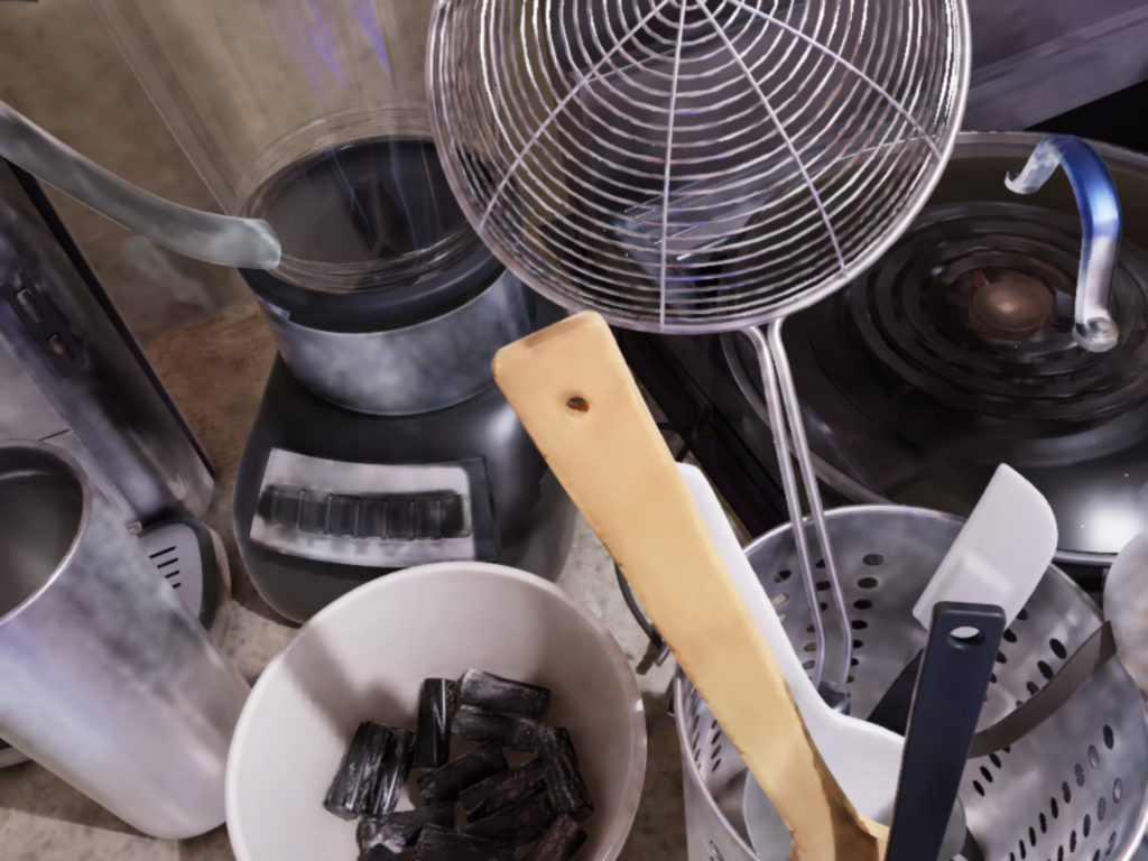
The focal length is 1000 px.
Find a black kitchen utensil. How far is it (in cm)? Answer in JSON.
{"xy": [943, 731], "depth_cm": 24.7}
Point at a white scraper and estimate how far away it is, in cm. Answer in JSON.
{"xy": [1011, 565], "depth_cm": 27.7}
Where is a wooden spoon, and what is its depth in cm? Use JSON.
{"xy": [684, 595], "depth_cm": 24.8}
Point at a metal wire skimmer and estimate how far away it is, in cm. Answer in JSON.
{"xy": [435, 49], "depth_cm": 29.2}
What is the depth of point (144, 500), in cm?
51.5
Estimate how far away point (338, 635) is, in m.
0.42
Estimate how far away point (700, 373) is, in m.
0.53
